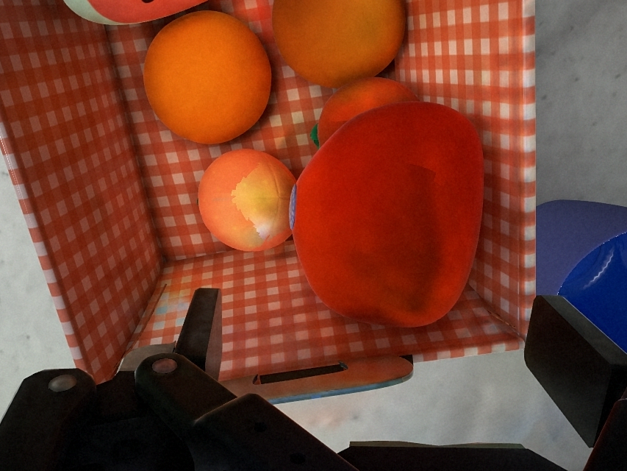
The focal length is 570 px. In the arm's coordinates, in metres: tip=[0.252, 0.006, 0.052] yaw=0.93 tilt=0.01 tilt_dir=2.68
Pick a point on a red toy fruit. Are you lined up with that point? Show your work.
Red toy fruit: at (397, 224)
Going straight down, the gripper lands at: (355, 266)
Error right in the picture ≈ 0.011 m
Error up in the picture ≈ 0.018 m
Picture right, in the arm's axes = (cos(yaw), sin(yaw)) = (cos(0.93), sin(0.93)) = (0.598, 0.802)
Picture up, in the arm's axes = (-sin(yaw), cos(yaw)) = (-0.802, 0.598)
Move = error right * picture right + error up * picture up = 0.011 * (0.598, 0.802) + 0.018 * (-0.802, 0.598) = (-0.008, 0.020) m
Goal = tip + move = (0.252, 0.006) + (-0.008, 0.020) = (0.244, 0.026) m
Length of the move = sqrt((-0.008)^2 + 0.020^2) = 0.022 m
Lined up (within 0.02 m)? 0.022 >= 0.02, so no
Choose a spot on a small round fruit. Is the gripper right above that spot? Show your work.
Small round fruit: at (248, 218)
Going straight down, the gripper lands at: (355, 266)
Error right in the picture ≈ -0.038 m
Error up in the picture ≈ 0.002 m
Picture right, in the arm's axes = (cos(yaw), sin(yaw)) = (cos(0.93), sin(0.93)) = (0.598, 0.802)
Picture up, in the arm's axes = (-sin(yaw), cos(yaw)) = (-0.802, 0.598)
Move = error right * picture right + error up * picture up = -0.038 * (0.598, 0.802) + 0.002 * (-0.802, 0.598) = (-0.024, -0.029) m
Goal = tip + move = (0.252, 0.006) + (-0.024, -0.029) = (0.228, -0.023) m
Length of the move = sqrt((-0.024)^2 + (-0.029)^2) = 0.038 m
Lined up (within 0.02 m)? 0.038 >= 0.02, so no
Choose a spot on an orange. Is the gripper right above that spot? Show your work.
Orange: at (217, 103)
Going straight down, the gripper lands at: (355, 266)
Error right in the picture ≈ -0.052 m
Error up in the picture ≈ 0.046 m
Picture right, in the arm's axes = (cos(yaw), sin(yaw)) = (cos(0.93), sin(0.93)) = (0.598, 0.802)
Picture up, in the arm's axes = (-sin(yaw), cos(yaw)) = (-0.802, 0.598)
Move = error right * picture right + error up * picture up = -0.052 * (0.598, 0.802) + 0.046 * (-0.802, 0.598) = (-0.068, -0.014) m
Goal = tip + move = (0.252, 0.006) + (-0.068, -0.014) = (0.184, -0.008) m
Length of the move = sqrt((-0.068)^2 + (-0.014)^2) = 0.069 m
Lined up (within 0.02 m)? 0.069 >= 0.02, so no
